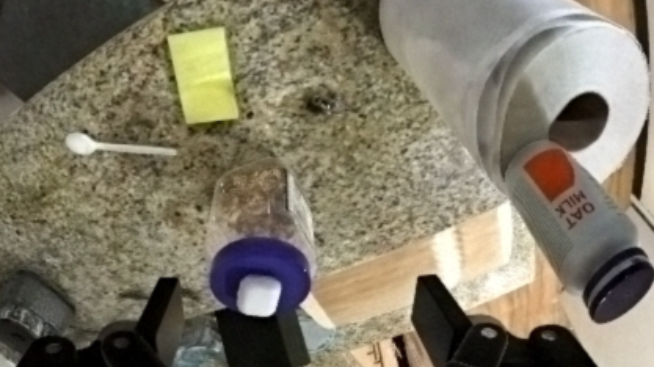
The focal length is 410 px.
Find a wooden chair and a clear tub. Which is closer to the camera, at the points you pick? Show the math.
Wooden chair: pixel (80, 3), depth ≈ 73.5 cm
Clear tub: pixel (261, 184), depth ≈ 48.2 cm
Depths: 48.2 < 73.5
Closer to the camera: clear tub
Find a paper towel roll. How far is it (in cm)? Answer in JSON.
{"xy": [555, 85], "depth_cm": 18.8}
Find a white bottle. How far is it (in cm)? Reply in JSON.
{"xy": [571, 248], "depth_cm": 15.0}
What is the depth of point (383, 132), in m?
0.522
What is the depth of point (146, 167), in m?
0.548
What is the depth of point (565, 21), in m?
0.176
